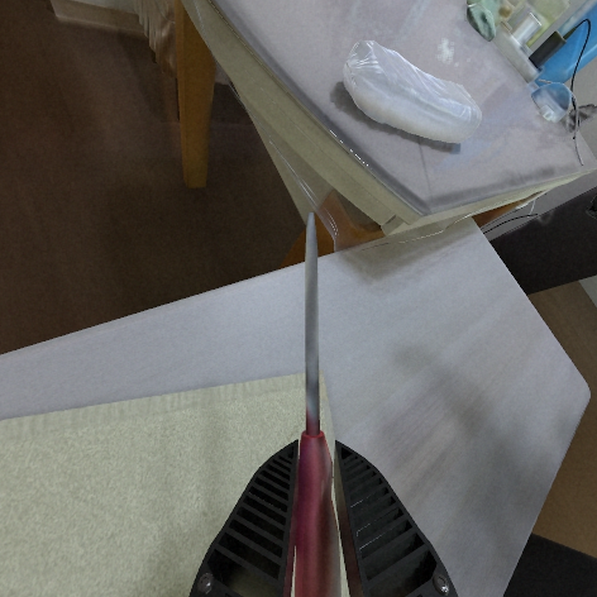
### Estimate the distance between the camera and the point at (230, 572). Answer in cm.
7.4

### the power strip at (526, 28) or the point at (161, 435) nearer to camera
point at (161, 435)

### The upturned bowl at (553, 96) is how far from the camera, in cm?
60.7

